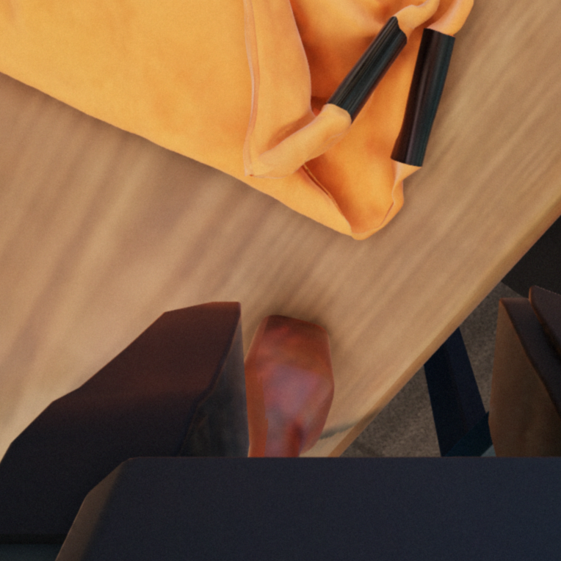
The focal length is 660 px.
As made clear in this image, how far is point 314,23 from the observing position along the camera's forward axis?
0.217 meters

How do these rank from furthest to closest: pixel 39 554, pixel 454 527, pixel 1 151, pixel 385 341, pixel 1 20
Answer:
pixel 385 341
pixel 1 151
pixel 1 20
pixel 39 554
pixel 454 527

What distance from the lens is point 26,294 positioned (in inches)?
11.31

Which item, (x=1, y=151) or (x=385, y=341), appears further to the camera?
(x=385, y=341)

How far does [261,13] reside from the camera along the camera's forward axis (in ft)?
0.597

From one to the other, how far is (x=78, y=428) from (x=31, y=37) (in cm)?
19.7

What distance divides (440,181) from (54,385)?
0.624ft

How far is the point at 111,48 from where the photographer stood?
222mm

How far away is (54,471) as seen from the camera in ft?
0.197

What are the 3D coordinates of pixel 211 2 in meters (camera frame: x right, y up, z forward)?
(-0.023, 0.092, 0.214)

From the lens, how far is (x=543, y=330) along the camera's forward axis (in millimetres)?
81

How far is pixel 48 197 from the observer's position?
0.267m

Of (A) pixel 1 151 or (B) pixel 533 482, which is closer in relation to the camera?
(B) pixel 533 482

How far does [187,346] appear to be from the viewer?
82 millimetres

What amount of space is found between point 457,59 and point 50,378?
219 millimetres

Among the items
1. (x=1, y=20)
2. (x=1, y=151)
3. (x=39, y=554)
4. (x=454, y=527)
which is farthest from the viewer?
(x=1, y=151)

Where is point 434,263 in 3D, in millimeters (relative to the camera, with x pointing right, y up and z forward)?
(63, 7, 264)

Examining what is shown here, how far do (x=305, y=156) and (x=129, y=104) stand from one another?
0.228 ft

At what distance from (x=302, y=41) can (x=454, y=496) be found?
223 millimetres

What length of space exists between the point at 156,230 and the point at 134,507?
249 mm

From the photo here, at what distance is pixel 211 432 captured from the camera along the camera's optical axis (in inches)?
2.90

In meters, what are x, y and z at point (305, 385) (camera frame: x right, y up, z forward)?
(0.009, -0.037, 0.239)

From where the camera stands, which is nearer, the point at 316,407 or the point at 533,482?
the point at 533,482
